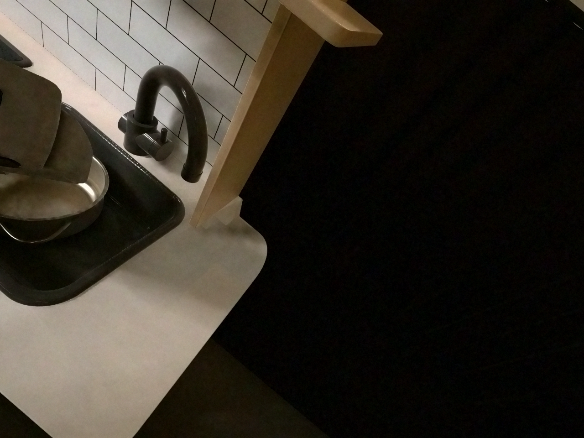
estimated depth of the tap lever located at (163, 145) ... 34.2 cm
estimated depth of the tap spout located at (192, 112) ... 26.2 cm
estimated depth of pixel (302, 94) ... 100.2 cm
estimated depth of pixel (493, 436) ... 106.5 cm
estimated depth of pixel (29, 404) ... 18.8 cm
estimated depth of pixel (26, 25) ... 38.8 cm
depth to pixel (493, 70) ... 75.5 cm
closest between pixel (110, 126) and pixel (272, 174) ... pixel (110, 126)
